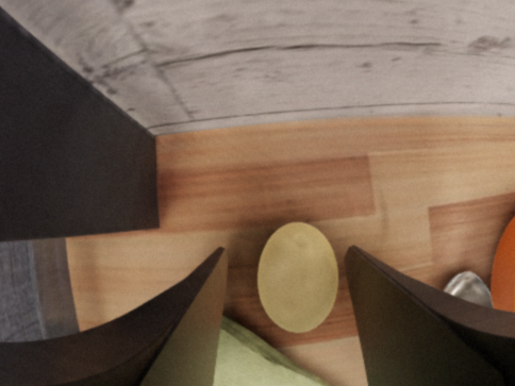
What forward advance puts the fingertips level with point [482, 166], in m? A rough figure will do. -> 0.04 m
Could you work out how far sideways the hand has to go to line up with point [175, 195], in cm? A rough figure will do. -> left: 5 cm
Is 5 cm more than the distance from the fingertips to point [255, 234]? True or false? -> true
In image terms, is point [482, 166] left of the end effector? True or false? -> false
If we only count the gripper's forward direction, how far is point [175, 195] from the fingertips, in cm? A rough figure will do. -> 3 cm
